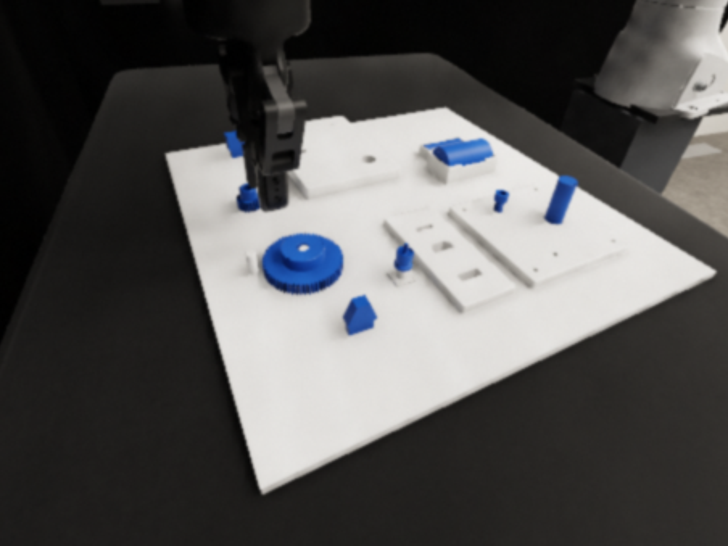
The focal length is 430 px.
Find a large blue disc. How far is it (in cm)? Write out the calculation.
Pixel: (322, 260)
Opposite edges: (262, 263), (343, 263)
Apparent size = 343 - 262 = 81 px
Real size: about 6.1 cm
Depth = focal length * real size / apparent size = 430 * 6.1 / 81 = 32.4 cm
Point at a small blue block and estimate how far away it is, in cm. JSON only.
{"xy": [358, 308], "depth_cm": 27.1}
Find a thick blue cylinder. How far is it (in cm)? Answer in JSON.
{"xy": [477, 147], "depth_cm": 45.3}
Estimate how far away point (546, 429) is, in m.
0.246
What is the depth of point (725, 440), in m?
0.245
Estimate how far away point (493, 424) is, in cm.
24.7
